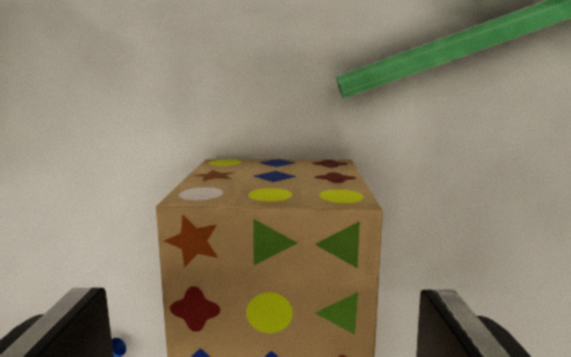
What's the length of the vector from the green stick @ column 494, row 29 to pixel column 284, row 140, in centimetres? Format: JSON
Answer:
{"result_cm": 7}
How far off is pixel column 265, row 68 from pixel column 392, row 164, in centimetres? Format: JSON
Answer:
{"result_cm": 6}
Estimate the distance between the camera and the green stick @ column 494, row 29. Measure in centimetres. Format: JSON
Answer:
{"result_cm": 12}
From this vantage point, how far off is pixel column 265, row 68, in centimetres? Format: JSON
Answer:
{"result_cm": 14}
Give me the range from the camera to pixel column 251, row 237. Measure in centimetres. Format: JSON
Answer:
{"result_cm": 9}
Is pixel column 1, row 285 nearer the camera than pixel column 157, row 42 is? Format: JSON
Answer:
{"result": false}
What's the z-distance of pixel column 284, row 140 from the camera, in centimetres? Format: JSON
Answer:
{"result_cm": 14}
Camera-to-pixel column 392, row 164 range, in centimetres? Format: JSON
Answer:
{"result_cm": 14}
